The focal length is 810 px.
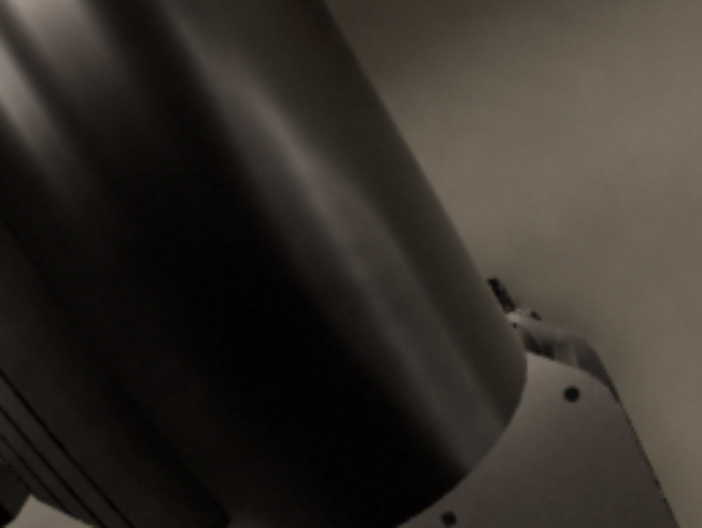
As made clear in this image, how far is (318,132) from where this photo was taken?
2.2cm

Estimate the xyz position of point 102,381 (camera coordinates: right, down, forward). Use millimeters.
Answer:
(-8, 4, 24)

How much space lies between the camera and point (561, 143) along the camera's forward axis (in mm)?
986

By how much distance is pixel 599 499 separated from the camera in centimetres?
61.5

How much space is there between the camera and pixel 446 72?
3.311 ft

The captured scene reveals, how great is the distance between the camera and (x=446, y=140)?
1.017 metres

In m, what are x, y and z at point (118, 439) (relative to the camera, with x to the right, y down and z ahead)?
(-0.007, 0.005, 0.024)

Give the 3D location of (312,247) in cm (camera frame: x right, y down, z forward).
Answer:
(-0.1, 0.0, 2.2)

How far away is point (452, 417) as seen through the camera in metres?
0.024

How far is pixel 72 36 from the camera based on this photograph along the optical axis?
19 mm

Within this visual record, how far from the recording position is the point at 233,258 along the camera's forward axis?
0.069 ft

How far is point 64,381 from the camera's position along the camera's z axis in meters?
0.023
